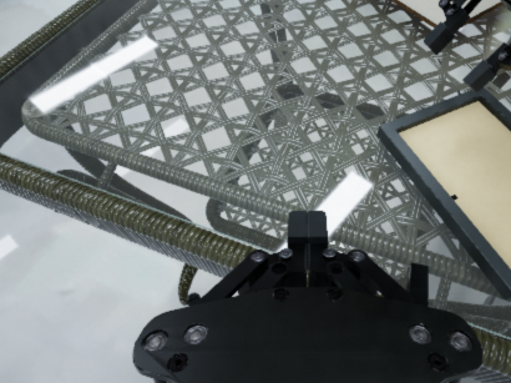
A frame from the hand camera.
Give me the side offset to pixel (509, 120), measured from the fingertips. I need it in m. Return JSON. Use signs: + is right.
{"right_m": 0.172}
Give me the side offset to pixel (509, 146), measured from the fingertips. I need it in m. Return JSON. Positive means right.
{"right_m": 0.167}
